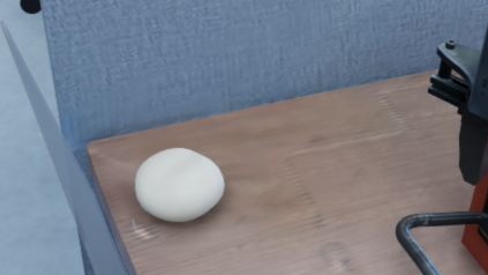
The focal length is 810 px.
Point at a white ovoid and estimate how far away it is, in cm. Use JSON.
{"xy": [174, 176], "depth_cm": 50.1}
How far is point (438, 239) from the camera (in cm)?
53.0
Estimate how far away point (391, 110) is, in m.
0.641
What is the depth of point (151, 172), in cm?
50.6
